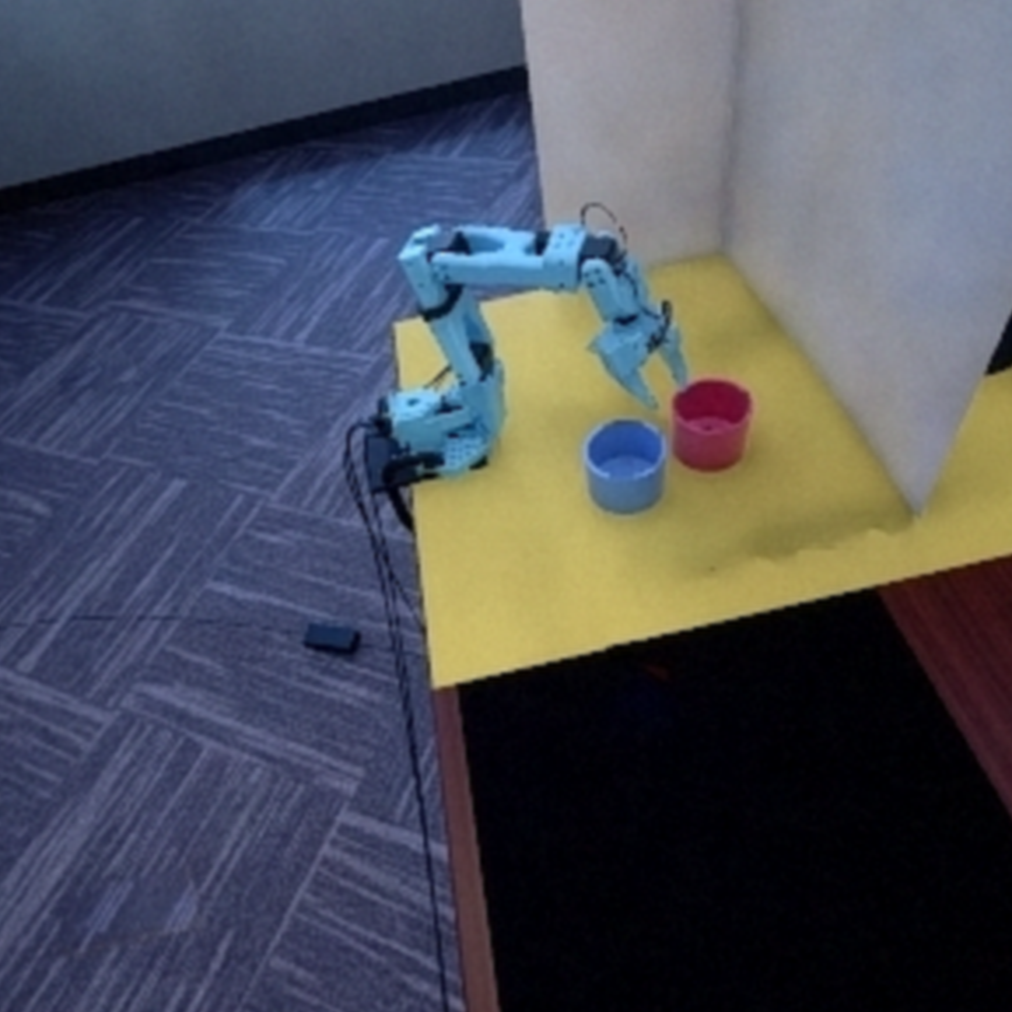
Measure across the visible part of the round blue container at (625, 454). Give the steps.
Physical span ~ 9.8 cm
Opposite edges: (625, 421), (625, 513)
Span in pixels = 513 - 421 = 92 px
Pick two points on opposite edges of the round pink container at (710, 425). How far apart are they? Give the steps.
Physical span ~ 10.0 cm
Opposite edges: (710, 379), (710, 471)
Span in pixels = 471 - 379 = 92 px
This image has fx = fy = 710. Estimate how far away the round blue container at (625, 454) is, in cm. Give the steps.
Distance = focal length * physical span / span in pixels = 710 * 9.8 / 92 = 75.6 cm
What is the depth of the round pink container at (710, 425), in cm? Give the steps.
Distance = focal length * physical span / span in pixels = 710 * 10.0 / 92 = 77.2 cm
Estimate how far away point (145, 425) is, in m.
2.122
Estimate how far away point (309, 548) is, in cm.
173.2
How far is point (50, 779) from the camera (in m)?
1.454
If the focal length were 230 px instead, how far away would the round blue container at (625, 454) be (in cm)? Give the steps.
Distance = focal length * physical span / span in pixels = 230 * 9.8 / 92 = 24.5 cm
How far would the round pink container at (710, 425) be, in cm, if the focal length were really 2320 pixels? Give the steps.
Distance = focal length * physical span / span in pixels = 2320 * 10.0 / 92 = 252.2 cm
